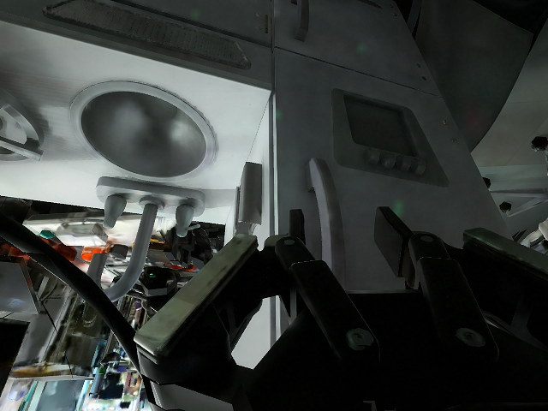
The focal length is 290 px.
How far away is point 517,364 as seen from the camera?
68 millimetres

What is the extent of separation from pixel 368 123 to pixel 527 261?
0.28 meters

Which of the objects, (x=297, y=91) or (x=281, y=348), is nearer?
(x=281, y=348)

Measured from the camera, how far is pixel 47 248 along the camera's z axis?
0.265ft

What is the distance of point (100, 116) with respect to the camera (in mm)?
370

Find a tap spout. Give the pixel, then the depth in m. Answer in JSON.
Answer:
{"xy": [98, 266], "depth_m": 0.426}

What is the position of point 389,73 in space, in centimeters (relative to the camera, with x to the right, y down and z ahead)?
(16.1, -18.5, 41.1)

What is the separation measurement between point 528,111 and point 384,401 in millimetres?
1855

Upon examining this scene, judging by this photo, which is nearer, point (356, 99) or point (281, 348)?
point (281, 348)

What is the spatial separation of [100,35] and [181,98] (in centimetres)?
8.9

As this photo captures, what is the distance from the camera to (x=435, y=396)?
61 mm

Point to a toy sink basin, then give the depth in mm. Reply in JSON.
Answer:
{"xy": [164, 129], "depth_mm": 426}

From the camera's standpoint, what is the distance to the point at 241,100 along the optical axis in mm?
316

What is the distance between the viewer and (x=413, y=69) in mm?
441

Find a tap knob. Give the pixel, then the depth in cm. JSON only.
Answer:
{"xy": [116, 206], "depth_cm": 42.0}

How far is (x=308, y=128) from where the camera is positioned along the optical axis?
0.971 feet

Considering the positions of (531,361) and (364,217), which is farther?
(364,217)

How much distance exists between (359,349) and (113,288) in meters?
0.40

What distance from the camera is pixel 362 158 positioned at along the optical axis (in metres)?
0.29

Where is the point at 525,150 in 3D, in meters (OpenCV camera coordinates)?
(1.379, -0.303, 1.613)
